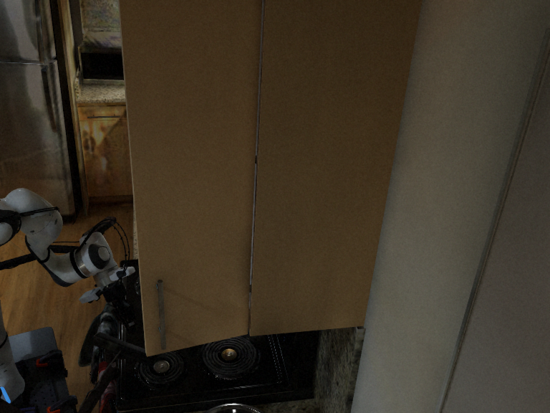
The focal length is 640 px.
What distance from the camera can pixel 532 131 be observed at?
2.831ft

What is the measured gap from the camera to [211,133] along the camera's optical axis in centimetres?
125.9

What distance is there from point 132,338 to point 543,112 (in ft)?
5.897

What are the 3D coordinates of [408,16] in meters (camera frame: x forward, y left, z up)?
(1.206, -0.253, 0.359)

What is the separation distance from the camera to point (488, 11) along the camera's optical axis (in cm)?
96.5

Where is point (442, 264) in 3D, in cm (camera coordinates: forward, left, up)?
(116.6, -30.8, -10.7)

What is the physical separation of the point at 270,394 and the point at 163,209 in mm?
1053

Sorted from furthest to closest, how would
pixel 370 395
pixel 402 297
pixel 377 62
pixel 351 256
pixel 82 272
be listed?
pixel 82 272
pixel 370 395
pixel 351 256
pixel 402 297
pixel 377 62

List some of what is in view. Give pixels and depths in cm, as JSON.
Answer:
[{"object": "cabinet door", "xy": [198, 76], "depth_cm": 118.5}, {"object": "burner", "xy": [158, 367], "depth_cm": 216.8}]

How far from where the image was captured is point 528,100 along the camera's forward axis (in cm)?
85.1

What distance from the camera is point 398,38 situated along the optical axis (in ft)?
4.025

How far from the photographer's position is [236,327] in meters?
1.577

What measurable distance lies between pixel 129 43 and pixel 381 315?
0.844 m

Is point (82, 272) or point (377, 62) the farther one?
point (82, 272)

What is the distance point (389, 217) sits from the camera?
1421 mm

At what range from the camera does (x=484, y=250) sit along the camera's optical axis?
0.990 m

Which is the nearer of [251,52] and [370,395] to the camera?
[251,52]

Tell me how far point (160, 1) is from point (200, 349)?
145.5cm
